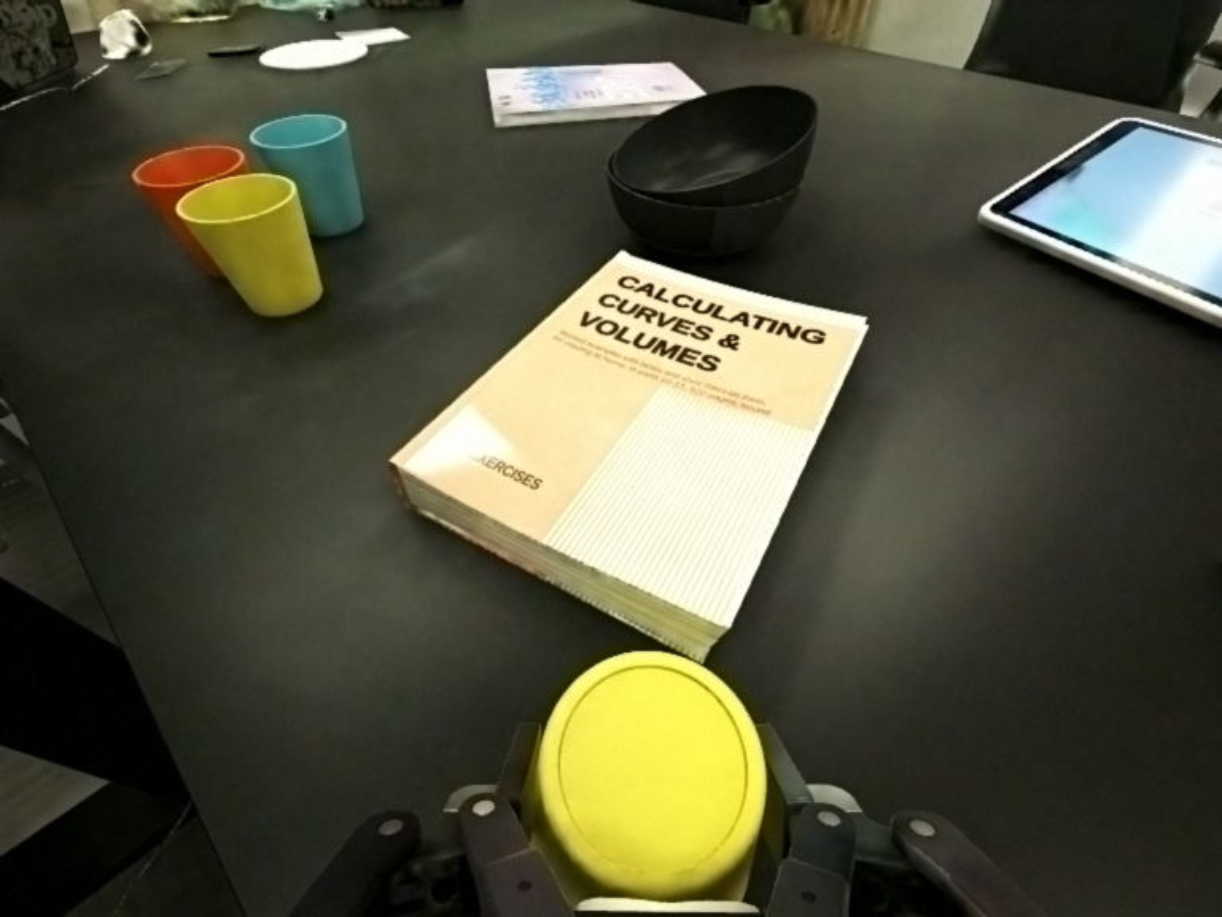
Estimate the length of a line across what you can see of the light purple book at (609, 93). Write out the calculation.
Actual size: about 28.3 cm
Edges: (490, 98), (701, 90)
Apparent size = sqrt((701 - 490)^2 + (98 - 90)^2) = 211 px
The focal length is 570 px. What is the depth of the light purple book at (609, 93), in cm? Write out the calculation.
Depth = focal length * actual size / apparent size = 570 * 28.3 / 211 = 76.5 cm
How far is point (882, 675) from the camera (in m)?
0.256
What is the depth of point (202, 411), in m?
0.375
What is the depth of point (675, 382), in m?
0.330
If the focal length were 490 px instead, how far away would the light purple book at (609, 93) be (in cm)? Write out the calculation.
Depth = focal length * actual size / apparent size = 490 * 28.3 / 211 = 65.7 cm
